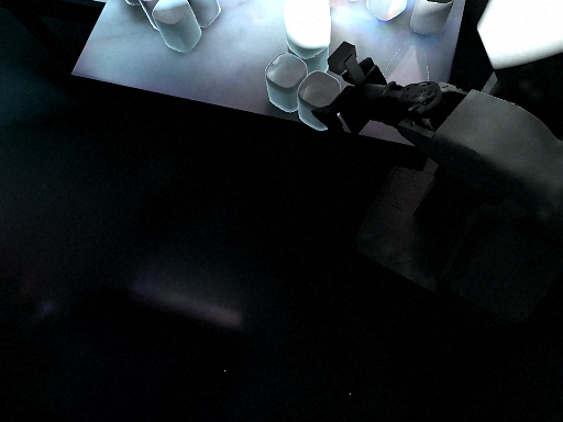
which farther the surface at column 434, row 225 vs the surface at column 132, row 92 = The surface at column 434, row 225
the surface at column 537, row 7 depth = 461mm
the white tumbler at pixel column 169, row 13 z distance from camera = 868mm
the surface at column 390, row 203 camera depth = 1308mm
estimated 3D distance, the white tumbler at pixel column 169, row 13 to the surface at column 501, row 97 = 665mm
